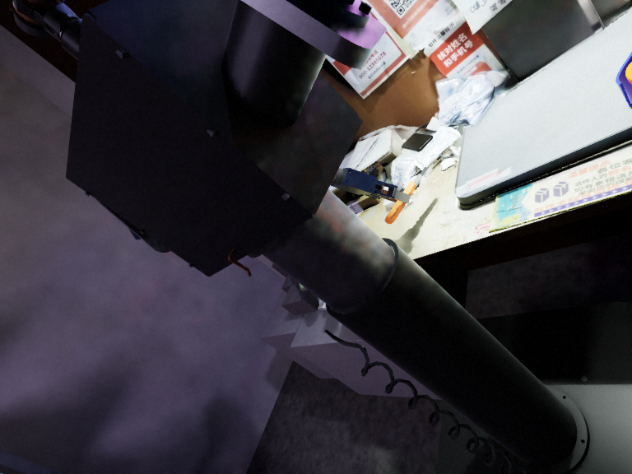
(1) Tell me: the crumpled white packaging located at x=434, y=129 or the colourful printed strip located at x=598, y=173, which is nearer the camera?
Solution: The colourful printed strip
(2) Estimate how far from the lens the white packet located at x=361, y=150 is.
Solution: 1.229 m
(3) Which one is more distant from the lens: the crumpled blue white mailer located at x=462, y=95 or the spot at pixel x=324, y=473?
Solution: The spot at pixel x=324, y=473
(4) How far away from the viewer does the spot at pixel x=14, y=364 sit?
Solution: 1.555 m
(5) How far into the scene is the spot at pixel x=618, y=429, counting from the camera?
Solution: 0.649 m
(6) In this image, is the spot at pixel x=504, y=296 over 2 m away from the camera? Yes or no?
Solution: No
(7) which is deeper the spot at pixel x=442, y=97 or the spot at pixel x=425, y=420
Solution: The spot at pixel x=425, y=420
